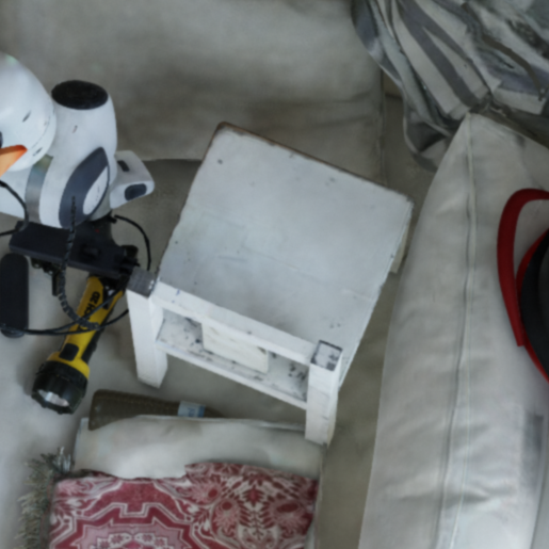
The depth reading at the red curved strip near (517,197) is 4.38 meters.
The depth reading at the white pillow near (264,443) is 4.69 meters.
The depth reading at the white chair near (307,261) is 4.51 meters.
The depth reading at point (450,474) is 4.37 meters.
